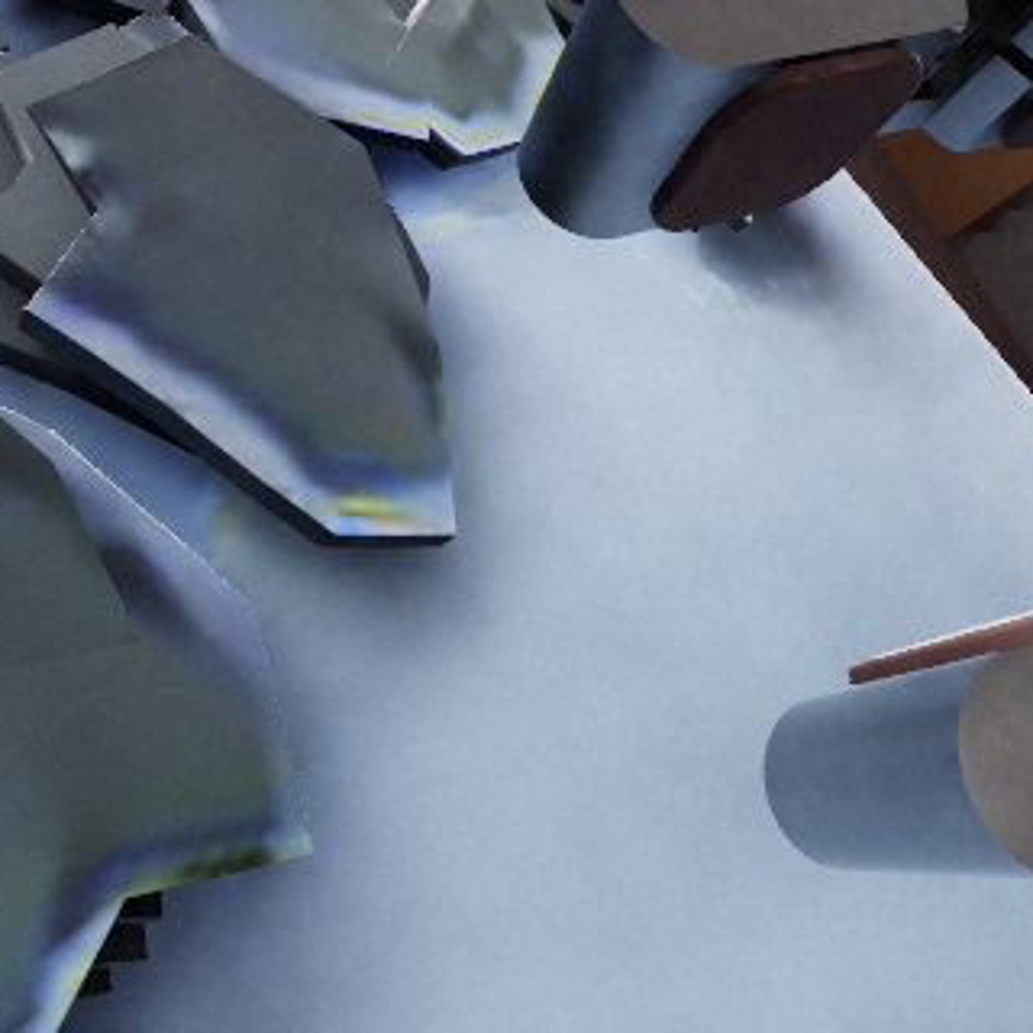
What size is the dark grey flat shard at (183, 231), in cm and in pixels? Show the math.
Real size ~ 7.1 cm
Edges: (32, 122), (445, 421)
Size in pixels = sqrt((445 - 32)**2 + (421 - 122)**2) = 510 px
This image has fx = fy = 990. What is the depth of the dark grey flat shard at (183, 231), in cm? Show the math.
Distance from the camera = focal length * real size / size in pixels = 990 * 7.1 / 510 = 13.8 cm
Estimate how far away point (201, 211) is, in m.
0.143
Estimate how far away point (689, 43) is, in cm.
10.4
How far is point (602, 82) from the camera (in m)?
0.111
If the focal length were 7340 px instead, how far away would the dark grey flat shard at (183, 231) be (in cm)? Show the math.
Distance from the camera = focal length * real size / size in pixels = 7340 * 7.1 / 510 = 102.2 cm
